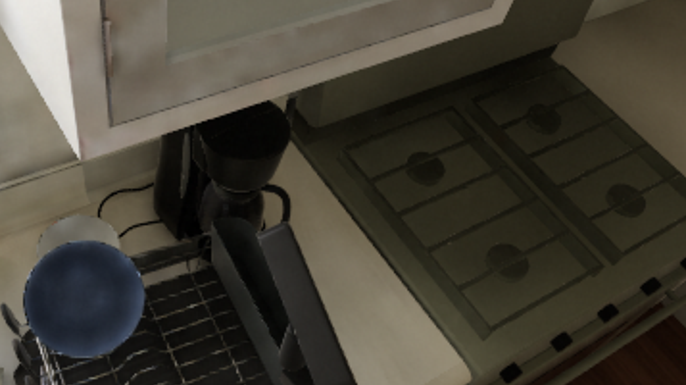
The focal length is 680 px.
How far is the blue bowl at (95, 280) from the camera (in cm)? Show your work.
Actual size ≈ 16.9 cm
Edge pixels: (23, 299), (143, 299)
Size in pixels = 143 - 23 = 120 px
Distance from the camera = focal length · actual size / size in pixels = 680 · 16.9 / 120 = 95.8 cm
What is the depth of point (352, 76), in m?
1.28
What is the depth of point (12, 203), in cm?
117.3
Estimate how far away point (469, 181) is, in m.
1.37
